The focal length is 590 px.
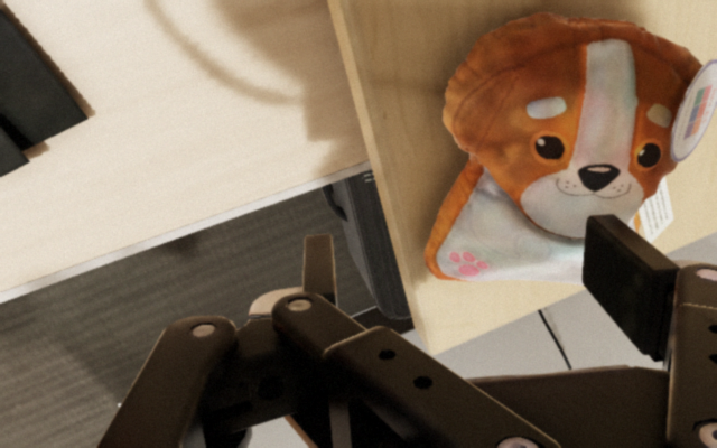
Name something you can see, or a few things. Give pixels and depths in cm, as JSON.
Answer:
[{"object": "orange plush puppy", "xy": [510, 215], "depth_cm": 23.6}]

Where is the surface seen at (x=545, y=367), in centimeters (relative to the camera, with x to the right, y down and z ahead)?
(37.2, 28.7, 117.1)

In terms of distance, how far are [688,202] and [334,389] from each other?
1.011 feet

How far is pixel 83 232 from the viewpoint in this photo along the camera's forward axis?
1.007 feet

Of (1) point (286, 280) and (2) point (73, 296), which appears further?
(1) point (286, 280)

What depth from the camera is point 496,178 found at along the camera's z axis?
230 mm

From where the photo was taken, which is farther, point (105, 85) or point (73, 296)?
point (73, 296)

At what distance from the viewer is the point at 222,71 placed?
284mm

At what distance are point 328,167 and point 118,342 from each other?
1.048 m

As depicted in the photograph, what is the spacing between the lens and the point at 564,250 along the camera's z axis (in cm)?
23.2

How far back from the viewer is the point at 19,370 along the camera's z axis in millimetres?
1182

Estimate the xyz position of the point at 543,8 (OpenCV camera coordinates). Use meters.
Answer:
(0.075, -0.087, 0.237)

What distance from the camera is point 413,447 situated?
80 mm

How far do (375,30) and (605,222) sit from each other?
4.47 inches

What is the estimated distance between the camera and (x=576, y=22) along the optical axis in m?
0.212

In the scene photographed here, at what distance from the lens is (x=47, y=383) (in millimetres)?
1223

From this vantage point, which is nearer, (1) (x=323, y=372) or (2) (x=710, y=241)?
(1) (x=323, y=372)

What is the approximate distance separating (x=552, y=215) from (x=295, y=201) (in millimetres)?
964
